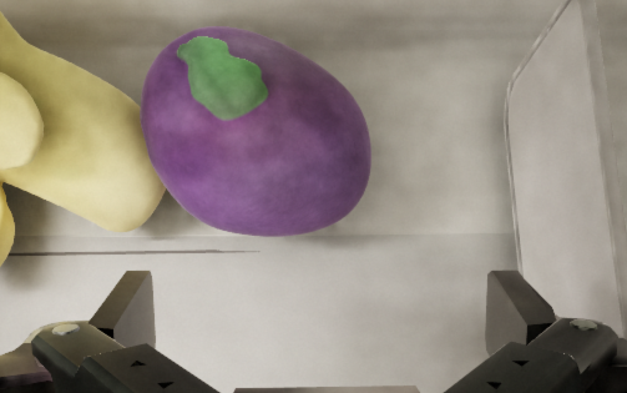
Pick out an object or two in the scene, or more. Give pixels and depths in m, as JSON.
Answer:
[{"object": "purple plushy", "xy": [248, 102], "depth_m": 0.229}]

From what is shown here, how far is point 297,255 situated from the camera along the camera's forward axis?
0.285m

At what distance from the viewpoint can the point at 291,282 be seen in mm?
283

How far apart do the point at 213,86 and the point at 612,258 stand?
12.4 centimetres

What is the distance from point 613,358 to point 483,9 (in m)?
0.193

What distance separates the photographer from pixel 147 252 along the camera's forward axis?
11.14 inches

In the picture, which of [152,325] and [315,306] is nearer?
[152,325]

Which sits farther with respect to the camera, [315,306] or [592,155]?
[315,306]

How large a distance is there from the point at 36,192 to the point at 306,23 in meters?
0.122

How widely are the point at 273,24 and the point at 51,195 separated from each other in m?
0.110

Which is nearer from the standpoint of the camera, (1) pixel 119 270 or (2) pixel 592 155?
(2) pixel 592 155

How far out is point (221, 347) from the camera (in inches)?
10.88

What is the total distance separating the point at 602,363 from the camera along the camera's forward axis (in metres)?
0.132

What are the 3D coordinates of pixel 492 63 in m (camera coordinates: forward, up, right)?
(0.307, 0.055, 0.074)

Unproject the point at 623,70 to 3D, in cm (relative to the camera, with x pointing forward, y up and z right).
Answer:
(30.9, 5.2, 12.8)

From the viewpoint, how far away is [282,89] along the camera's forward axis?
0.234 metres

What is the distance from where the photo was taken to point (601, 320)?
20.8cm

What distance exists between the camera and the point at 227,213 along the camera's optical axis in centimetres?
24.1
